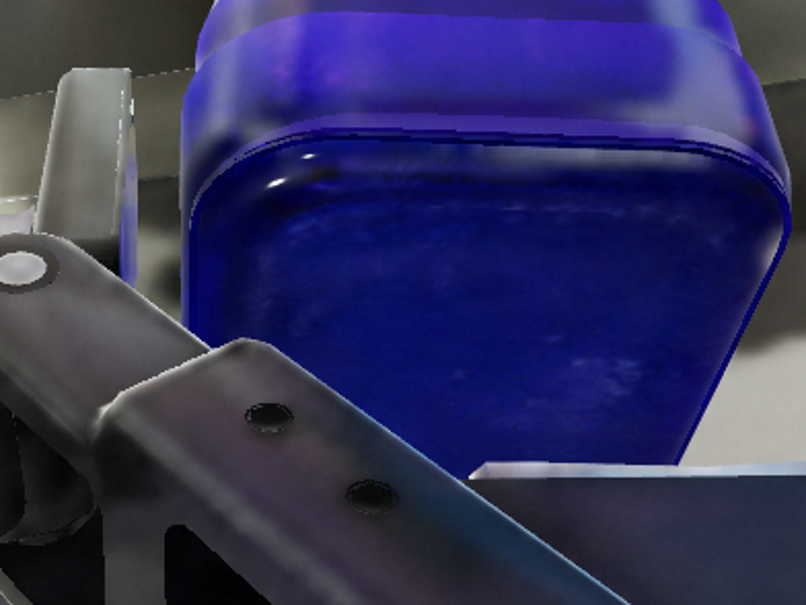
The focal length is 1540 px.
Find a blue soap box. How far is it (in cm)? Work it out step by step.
Position in the image: (576, 241)
Opposite edges: (181, 236), (778, 261)
Apparent size = √((778 - 181)² + (261 - 236)²) = 598 px
Real size ≈ 6.3 cm
Distance = focal length × real size / apparent size = 1540 × 6.3 / 598 = 16.2 cm
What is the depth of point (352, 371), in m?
0.18
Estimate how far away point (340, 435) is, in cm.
9.0
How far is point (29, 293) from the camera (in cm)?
11.2
